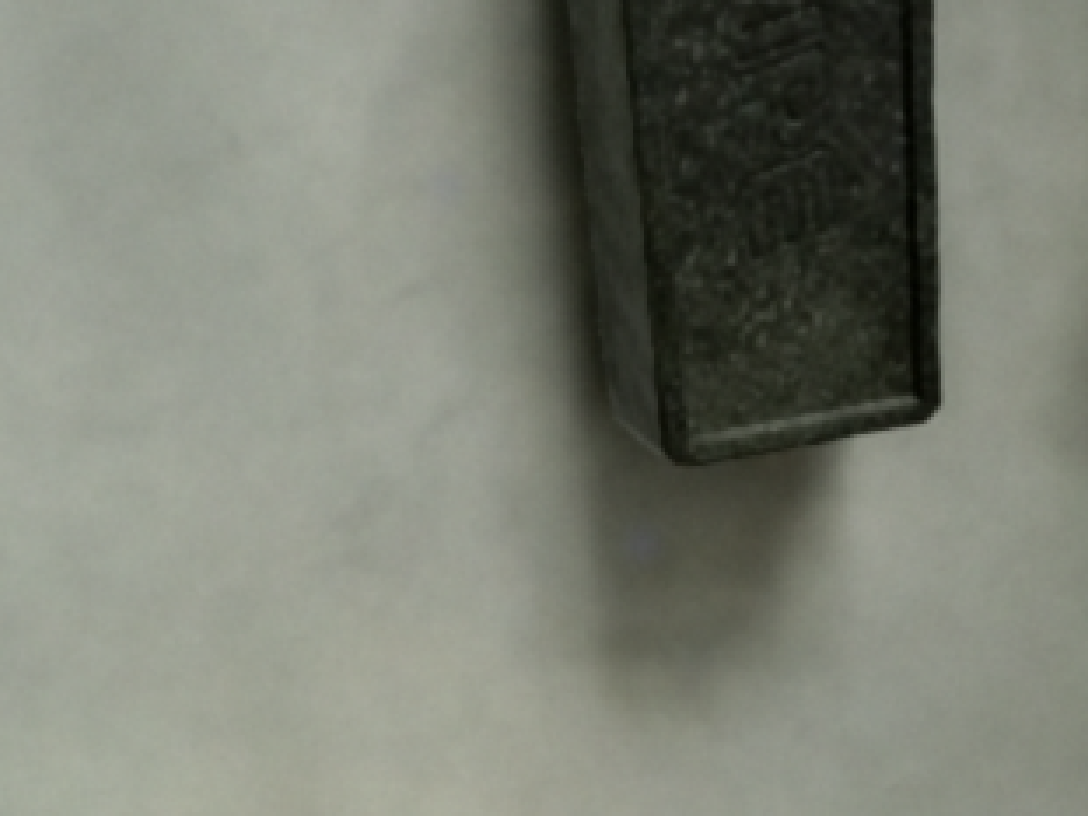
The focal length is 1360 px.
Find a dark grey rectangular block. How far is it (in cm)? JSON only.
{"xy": [764, 5], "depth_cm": 20.3}
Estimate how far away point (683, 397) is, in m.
0.22
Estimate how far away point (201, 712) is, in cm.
25.6
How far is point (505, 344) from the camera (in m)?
0.24
